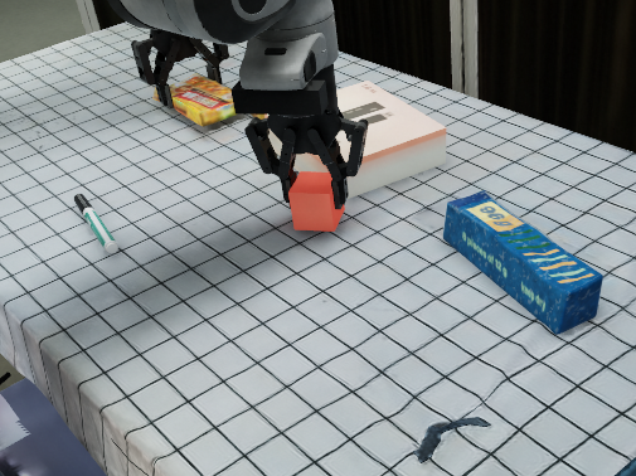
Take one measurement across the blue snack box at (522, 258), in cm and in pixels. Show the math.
Physical size ≈ 6.9 cm
Edges: (499, 286), (543, 233)
Size in the image = √((543 − 499)² + (286 − 233)²) = 69 px
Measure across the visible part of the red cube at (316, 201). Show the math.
Physical size ≈ 6.7 cm
Edges: (316, 172), (316, 230)
Size in the image = 230 − 172 = 58 px
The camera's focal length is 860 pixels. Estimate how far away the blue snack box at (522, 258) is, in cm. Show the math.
Distance = focal length × physical size / size in the image = 860 × 6.9 / 69 = 86.0 cm
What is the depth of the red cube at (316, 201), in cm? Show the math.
Distance = focal length × physical size / size in the image = 860 × 6.7 / 58 = 99.3 cm
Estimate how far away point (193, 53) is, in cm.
126.3
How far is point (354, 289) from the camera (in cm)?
90.1
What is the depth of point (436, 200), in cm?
102.9
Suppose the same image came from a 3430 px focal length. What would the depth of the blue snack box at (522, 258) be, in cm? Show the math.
Distance = focal length × physical size / size in the image = 3430 × 6.9 / 69 = 343.0 cm
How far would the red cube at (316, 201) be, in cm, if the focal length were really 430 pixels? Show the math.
Distance = focal length × physical size / size in the image = 430 × 6.7 / 58 = 49.7 cm
